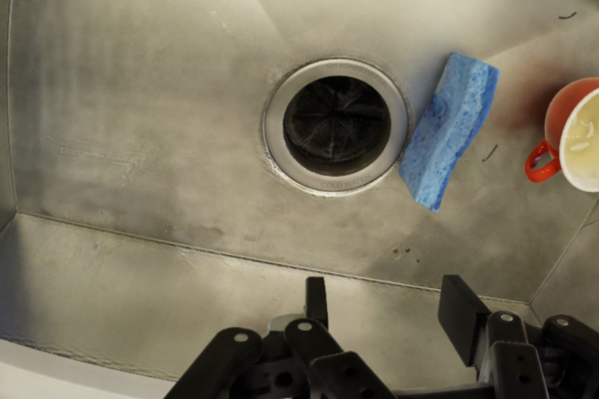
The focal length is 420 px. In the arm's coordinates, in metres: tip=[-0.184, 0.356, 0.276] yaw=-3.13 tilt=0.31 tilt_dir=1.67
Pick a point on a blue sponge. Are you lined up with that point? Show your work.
Blue sponge: pixel (438, 134)
Going straight down, the gripper lands at: (331, 102)
Offset right in the image ≈ 0.065 m
Offset up in the image ≈ 0.014 m (as if seen from straight overhead; perspective puts the point's pixel below the landing spot)
Image right, in the arm's axes = (cos(yaw), sin(yaw)) = (cos(-3.13), sin(-3.13)) = (-1.000, -0.012)
Image up, in the arm's axes = (-sin(yaw), cos(yaw)) = (0.012, -1.000)
Move = offset right · image right + offset up · image up = 0.065 · (-1.000, -0.012) + 0.014 · (0.012, -1.000) = (-0.065, -0.015) m
New position = tip + move = (-0.184, 0.356) + (-0.065, -0.015) = (-0.249, 0.341) m
Length of the move = √((-0.065)² + (-0.015)²) = 0.067 m
Lined up (within 0.02 m)? 0.067 ≥ 0.02, so no
